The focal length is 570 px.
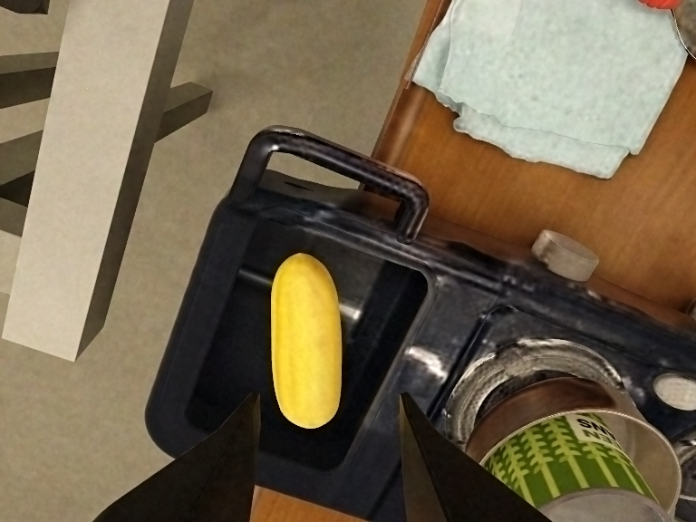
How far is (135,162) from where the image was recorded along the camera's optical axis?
285 mm

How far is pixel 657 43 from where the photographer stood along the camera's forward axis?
0.25 m

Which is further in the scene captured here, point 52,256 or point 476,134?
point 52,256

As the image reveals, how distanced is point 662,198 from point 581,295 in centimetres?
7.5

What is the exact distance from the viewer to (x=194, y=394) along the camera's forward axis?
0.980 feet

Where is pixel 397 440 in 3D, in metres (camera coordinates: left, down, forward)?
(-0.024, 0.088, 0.278)

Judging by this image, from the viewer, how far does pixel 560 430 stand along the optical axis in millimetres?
242

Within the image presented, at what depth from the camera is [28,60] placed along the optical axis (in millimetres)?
672

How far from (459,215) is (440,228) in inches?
1.05

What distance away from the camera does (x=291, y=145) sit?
225mm

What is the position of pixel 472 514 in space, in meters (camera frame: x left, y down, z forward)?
(-0.025, 0.052, 0.116)

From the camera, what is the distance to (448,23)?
0.810ft

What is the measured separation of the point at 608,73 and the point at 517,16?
49 millimetres

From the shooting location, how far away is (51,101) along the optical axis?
26.0 centimetres

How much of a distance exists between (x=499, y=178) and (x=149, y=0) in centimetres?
17.7
